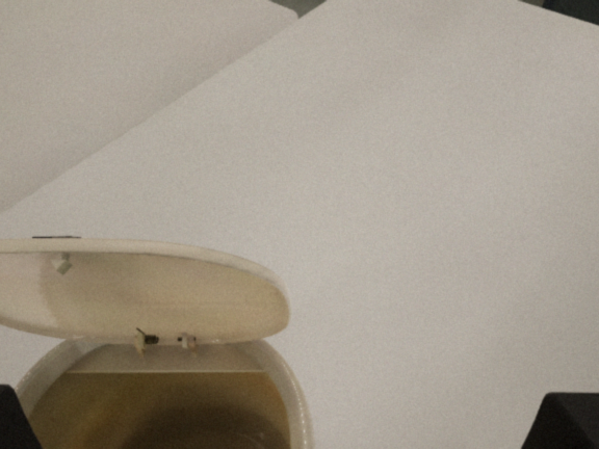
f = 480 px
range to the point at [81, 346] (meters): 0.213
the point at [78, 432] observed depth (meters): 0.254
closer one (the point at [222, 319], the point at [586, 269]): point at [222, 319]
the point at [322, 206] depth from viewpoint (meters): 0.441
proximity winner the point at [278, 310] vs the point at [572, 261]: point at [278, 310]
